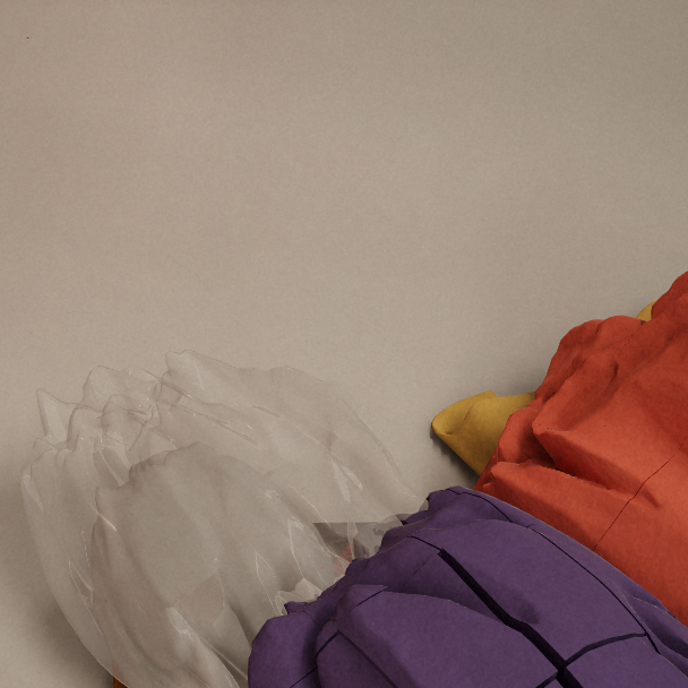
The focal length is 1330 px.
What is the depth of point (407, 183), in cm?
70.9
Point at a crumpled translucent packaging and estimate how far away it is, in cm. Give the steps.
Location: (254, 497)
Endpoints: (89, 651), (290, 367)
Span in the image = √((290 - 89)² + (651 - 367)²) = 348 px
Physical span ≈ 12.7 cm
Depth = focal length × physical span / span in the image = 1330 × 12.7 / 348 = 48.5 cm
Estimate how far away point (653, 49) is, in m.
0.801
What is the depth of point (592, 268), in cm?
66.3
